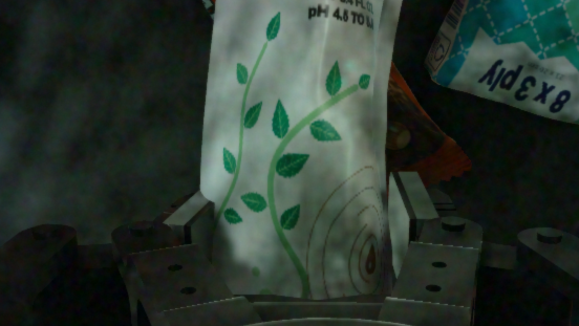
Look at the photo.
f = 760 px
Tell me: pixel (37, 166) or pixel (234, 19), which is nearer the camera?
pixel (234, 19)
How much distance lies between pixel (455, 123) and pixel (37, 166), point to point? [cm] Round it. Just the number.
15
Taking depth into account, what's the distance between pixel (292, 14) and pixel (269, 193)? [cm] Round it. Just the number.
4
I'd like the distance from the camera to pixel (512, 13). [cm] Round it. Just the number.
23
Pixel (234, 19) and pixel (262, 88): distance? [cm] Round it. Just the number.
2
